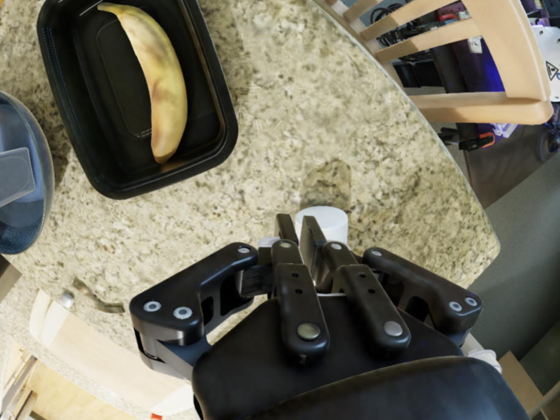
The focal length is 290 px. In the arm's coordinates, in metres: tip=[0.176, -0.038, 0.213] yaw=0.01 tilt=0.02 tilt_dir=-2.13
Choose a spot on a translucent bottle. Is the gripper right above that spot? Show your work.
Translucent bottle: pixel (11, 176)
Going straight down, the gripper lands at: (276, 177)
Offset right in the image ~ -0.276 m
Offset up in the image ~ 0.005 m
Image right, in the arm's axes = (cos(yaw), sin(yaw)) = (cos(0.01), sin(0.01)) = (1.000, 0.010)
Image up, in the arm's axes = (-sin(yaw), cos(yaw)) = (-0.010, 1.000)
Move = offset right * image right + offset up * image up = -0.276 * (1.000, 0.010) + 0.005 * (-0.010, 1.000) = (-0.276, 0.002) m
New position = tip + move = (0.176, -0.038) + (-0.276, 0.002) = (-0.100, -0.036) m
Length of the move = sqrt((-0.276)**2 + 0.002**2) = 0.276 m
Lined up (within 0.02 m)? 0.276 >= 0.02, so no
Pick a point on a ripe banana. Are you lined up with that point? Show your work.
Ripe banana: pixel (160, 73)
Going straight down, the gripper lands at: (276, 177)
Offset right in the image ~ -0.106 m
Offset up in the image ~ 0.094 m
Image right, in the arm's axes = (cos(yaw), sin(yaw)) = (cos(0.01), sin(0.01)) = (1.000, 0.010)
Image up, in the arm's axes = (-sin(yaw), cos(yaw)) = (-0.010, 1.000)
Move = offset right * image right + offset up * image up = -0.106 * (1.000, 0.010) + 0.094 * (-0.010, 1.000) = (-0.107, 0.093) m
New position = tip + move = (0.176, -0.038) + (-0.107, 0.093) = (0.069, 0.055) m
Length of the move = sqrt((-0.107)**2 + 0.093**2) = 0.142 m
Lined up (within 0.02 m)? 0.142 >= 0.02, so no
